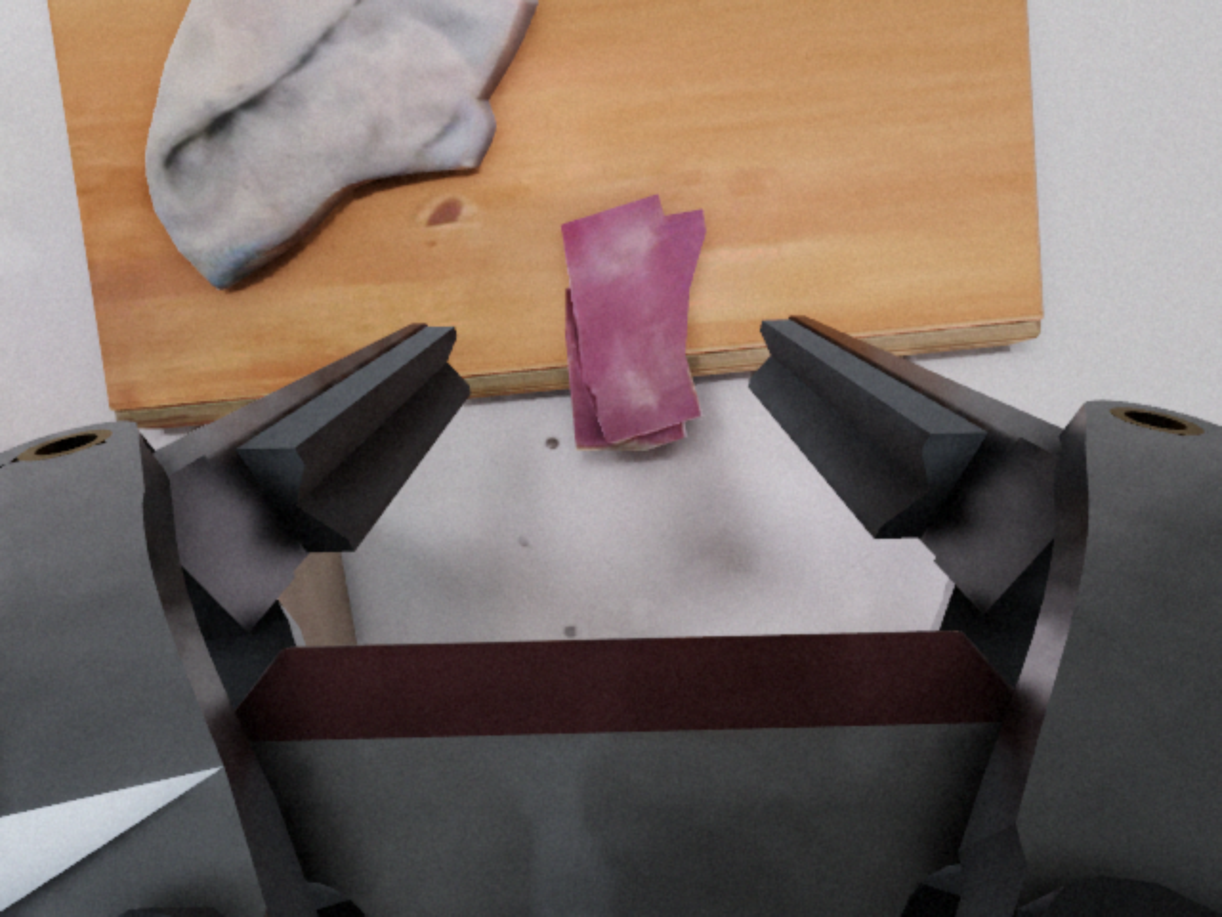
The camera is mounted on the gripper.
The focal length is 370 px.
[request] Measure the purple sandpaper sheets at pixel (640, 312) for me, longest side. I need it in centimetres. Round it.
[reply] roughly 11 centimetres
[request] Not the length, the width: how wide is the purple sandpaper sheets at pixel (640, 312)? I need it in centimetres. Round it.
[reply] roughly 5 centimetres
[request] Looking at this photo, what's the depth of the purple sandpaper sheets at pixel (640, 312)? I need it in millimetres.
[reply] roughly 161 millimetres
